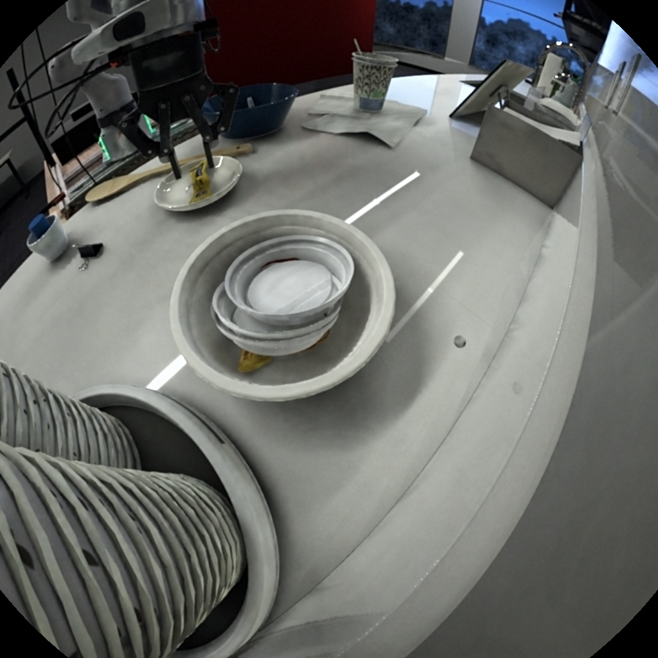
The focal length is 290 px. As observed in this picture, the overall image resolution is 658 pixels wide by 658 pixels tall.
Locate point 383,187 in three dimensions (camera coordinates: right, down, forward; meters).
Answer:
(0.068, -0.177, 0.327)

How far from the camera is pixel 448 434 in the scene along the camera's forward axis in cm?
18.9

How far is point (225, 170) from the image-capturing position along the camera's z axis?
335mm

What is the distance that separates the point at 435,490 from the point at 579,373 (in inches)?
3.75

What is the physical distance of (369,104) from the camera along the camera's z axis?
44.5 centimetres

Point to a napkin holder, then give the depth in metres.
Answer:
(542,168), 0.308 metres

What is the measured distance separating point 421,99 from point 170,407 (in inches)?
32.50

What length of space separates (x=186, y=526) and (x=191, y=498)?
2.4 cm

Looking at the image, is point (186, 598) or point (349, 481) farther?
point (349, 481)

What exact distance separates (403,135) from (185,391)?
1.649 feet

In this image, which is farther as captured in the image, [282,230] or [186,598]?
[282,230]

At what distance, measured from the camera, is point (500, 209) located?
32.2 cm

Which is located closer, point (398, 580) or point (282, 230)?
point (398, 580)

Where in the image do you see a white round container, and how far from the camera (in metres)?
[276,304], 0.199 metres

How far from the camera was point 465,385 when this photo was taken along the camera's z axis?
0.207 m

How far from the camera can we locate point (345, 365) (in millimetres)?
158

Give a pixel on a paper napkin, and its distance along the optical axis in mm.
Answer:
[394,121], 447 mm

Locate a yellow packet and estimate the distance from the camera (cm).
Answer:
(196, 174), 31.8 cm

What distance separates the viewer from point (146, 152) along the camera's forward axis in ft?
0.772

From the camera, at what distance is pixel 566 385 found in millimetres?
101

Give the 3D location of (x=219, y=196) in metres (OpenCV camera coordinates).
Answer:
(-0.128, -0.154, 0.298)
